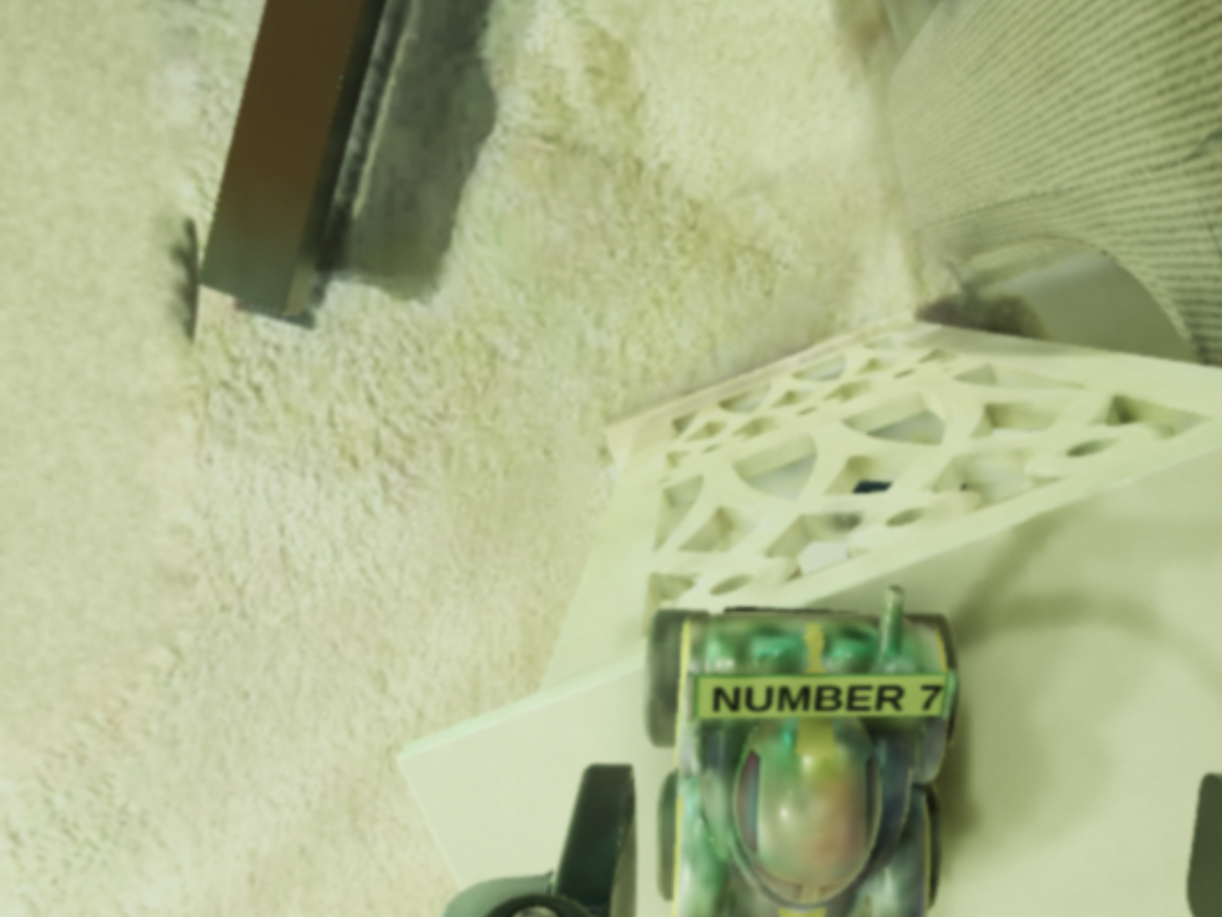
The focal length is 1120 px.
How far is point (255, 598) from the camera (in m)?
1.01
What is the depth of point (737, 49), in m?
0.92
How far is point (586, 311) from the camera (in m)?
0.96
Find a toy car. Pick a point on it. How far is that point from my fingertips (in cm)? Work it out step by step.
Where the fingertips would meet: at (904, 795), depth: about 16.7 cm
Toy car: at (785, 867), depth: about 21.1 cm
Forward = object depth - fingertip depth = 21.1 - 16.7 = 4.4 cm
Right of the fingertips: about -1.6 cm
Down from the fingertips: about 2.3 cm
Straight-line distance = sqrt(forward^2 + right^2 + down^2) = sqrt(4.4^2 + (-1.6)^2 + 2.3^2) = 5.2 cm
